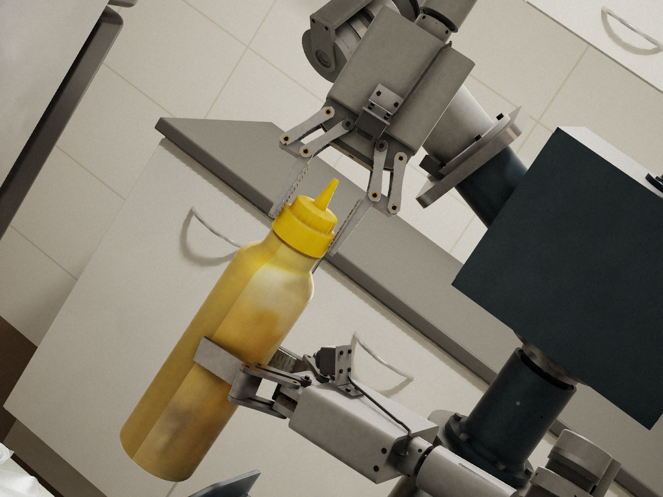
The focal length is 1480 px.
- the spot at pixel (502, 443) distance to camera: 6 ft.
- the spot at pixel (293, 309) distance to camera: 4 ft.
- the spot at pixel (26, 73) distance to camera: 5 ft.
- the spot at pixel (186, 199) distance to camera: 10 ft.
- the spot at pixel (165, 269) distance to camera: 11 ft.
